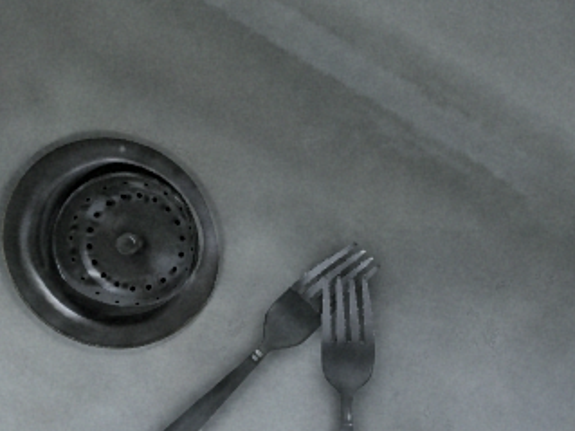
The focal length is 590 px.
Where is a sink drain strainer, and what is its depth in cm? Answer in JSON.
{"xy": [143, 253], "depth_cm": 34.5}
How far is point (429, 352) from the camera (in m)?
0.314
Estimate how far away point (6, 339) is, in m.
0.314
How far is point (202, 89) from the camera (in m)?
0.294
